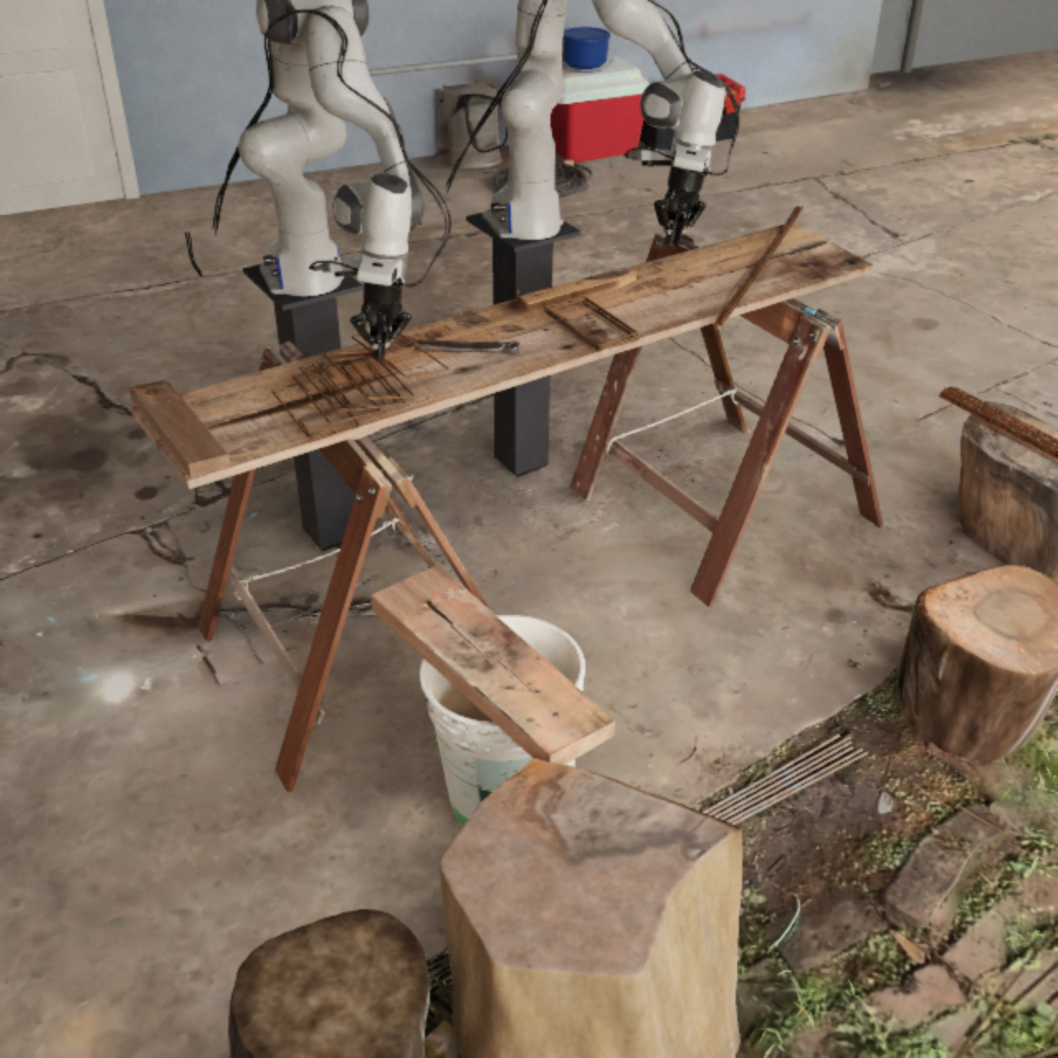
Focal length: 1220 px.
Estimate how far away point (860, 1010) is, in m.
2.21
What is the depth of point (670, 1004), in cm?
190.1
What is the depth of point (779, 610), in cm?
304.2
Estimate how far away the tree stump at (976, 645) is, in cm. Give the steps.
Real size ≈ 41.7 cm
Edges: (976, 571), (976, 760)
Size in the image = 760 − 571 = 189 px
Depth = focal length × real size / size in the image = 1220 × 41.7 / 189 = 269.2 cm
